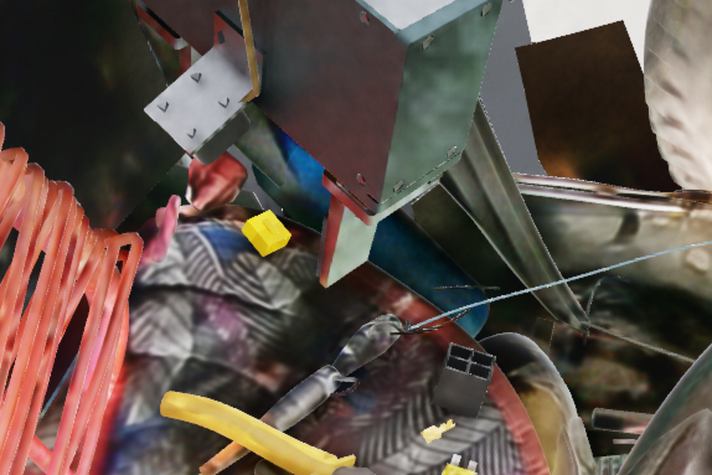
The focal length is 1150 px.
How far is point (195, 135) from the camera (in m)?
0.410
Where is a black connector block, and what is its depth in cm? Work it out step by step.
Pixel: (473, 377)
Edges: (454, 410), (473, 349)
Apparent span = sqrt((473 - 454)^2 + (410 - 349)^2) = 64 px
True span: about 3.7 cm
Depth = focal length * true span / apparent span = 1150 * 3.7 / 64 = 66.5 cm
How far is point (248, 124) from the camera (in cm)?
42.7
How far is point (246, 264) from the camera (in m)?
0.708
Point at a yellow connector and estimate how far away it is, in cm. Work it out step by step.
Pixel: (264, 225)
Edges: (253, 217), (279, 248)
Apparent span = sqrt((279 - 253)^2 + (248 - 217)^2) = 40 px
True span: about 2.5 cm
Depth = focal length * true span / apparent span = 1150 * 2.5 / 40 = 71.9 cm
